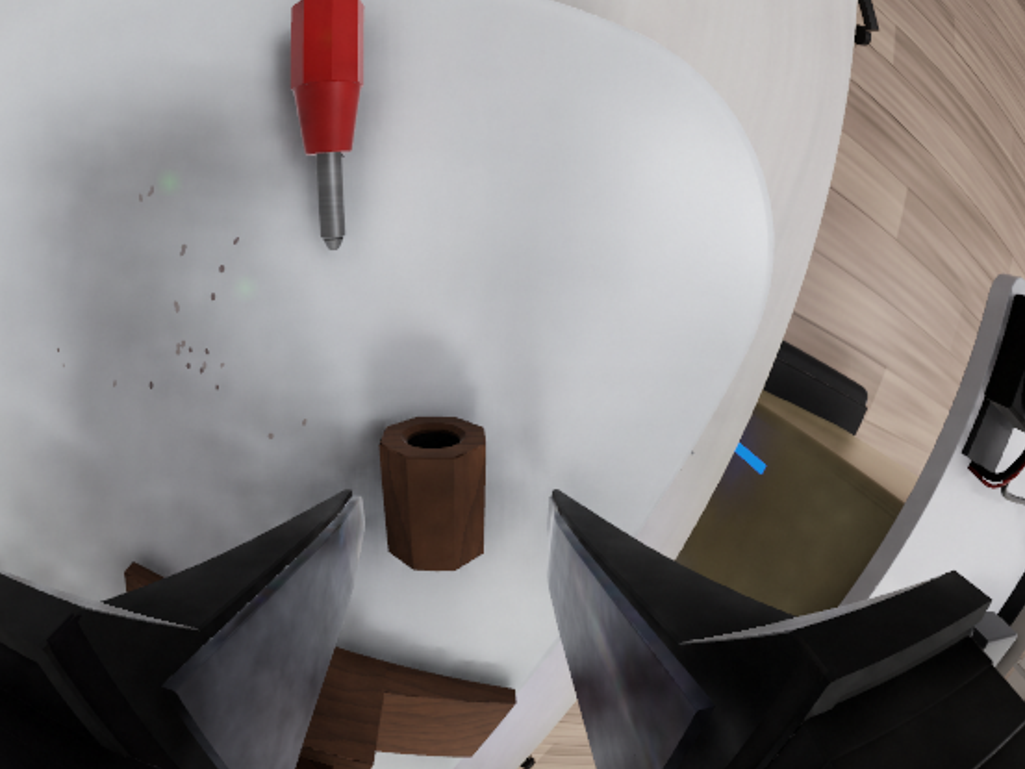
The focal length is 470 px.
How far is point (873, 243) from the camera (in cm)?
86.1
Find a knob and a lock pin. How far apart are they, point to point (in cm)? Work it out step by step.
Knob: at (442, 471), depth: about 8.2 cm
Lock pin: at (316, 58), depth: about 6.7 cm
Difference in the image plane: about 7.6 cm
Depth difference = 8.2 - 6.7 = 1.5 cm
Total distance = sqrt(difference in the image plane^2 + depth difference^2) = sqrt(7.6^2 + 1.5^2) = 7.7 cm
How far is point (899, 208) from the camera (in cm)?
83.2
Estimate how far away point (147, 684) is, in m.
0.032
